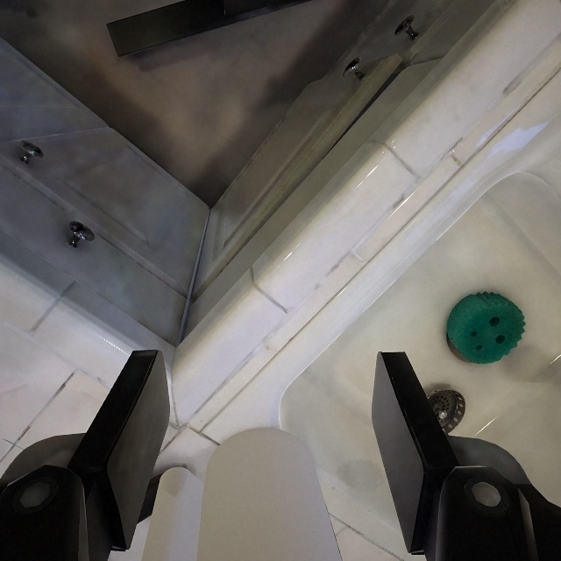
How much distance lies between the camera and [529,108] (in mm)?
348

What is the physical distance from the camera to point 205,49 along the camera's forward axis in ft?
3.674

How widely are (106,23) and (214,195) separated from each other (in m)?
0.483

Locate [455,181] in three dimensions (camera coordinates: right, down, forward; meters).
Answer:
(0.143, -0.081, 0.363)

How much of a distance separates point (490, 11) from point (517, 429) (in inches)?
22.58

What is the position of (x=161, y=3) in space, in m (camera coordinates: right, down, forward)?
(-0.288, -0.671, 1.075)

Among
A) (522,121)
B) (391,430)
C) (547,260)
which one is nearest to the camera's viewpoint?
(391,430)

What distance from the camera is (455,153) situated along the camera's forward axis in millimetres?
356

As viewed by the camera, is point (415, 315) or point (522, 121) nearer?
point (522, 121)

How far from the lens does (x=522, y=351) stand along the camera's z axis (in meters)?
0.674

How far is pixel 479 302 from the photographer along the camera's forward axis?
0.607 metres

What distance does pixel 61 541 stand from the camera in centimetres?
5.8

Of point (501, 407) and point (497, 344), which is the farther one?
point (501, 407)

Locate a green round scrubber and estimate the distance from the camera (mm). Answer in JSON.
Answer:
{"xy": [472, 336], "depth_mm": 614}

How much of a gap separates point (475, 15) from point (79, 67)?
39.65 inches

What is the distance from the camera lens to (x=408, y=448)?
0.081 m

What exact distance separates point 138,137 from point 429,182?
100.3 cm

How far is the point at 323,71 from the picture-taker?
3.823 feet
